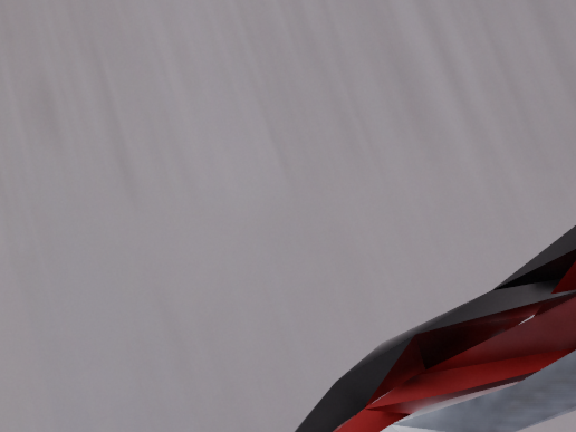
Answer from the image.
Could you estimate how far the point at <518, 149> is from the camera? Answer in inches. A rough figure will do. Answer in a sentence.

The depth of the point at <518, 149> is 12 inches.

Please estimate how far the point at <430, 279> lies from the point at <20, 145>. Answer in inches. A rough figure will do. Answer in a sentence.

The point at <430, 279> and the point at <20, 145> sit about 4 inches from each other.

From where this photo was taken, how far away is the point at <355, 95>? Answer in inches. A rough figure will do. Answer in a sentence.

In camera coordinates, the point at <355, 95> has a depth of 13 inches.

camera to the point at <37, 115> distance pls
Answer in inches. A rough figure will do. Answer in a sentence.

Along the camera's viewing axis, the point at <37, 115> is 14 inches out.

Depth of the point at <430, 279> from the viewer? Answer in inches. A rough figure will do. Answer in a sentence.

The point at <430, 279> has a depth from the camera of 12 inches.

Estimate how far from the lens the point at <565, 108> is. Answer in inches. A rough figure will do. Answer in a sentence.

The depth at the point at <565, 108> is 13 inches.

